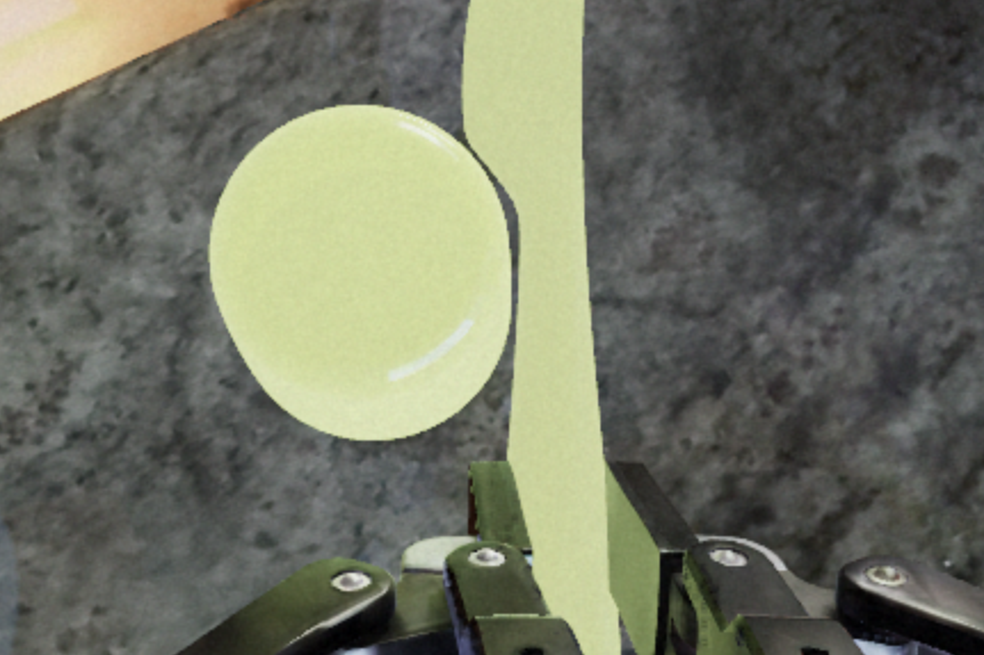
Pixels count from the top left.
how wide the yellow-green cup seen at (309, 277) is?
About 6 centimeters
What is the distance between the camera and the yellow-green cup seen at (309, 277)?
About 17 centimeters
